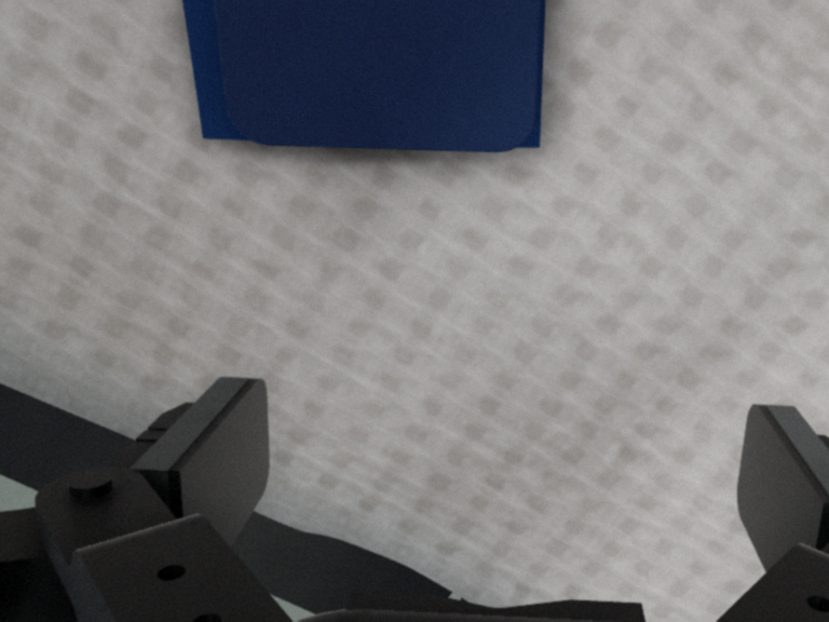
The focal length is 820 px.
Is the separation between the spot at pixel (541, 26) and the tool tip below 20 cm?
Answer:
yep
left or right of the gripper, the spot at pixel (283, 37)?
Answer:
It's left for the spot at pixel (283, 37).
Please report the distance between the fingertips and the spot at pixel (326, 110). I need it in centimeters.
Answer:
Something like 7 cm.
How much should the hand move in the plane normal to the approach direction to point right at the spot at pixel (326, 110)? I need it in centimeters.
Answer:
Move 3 cm to the left and 6 cm up.
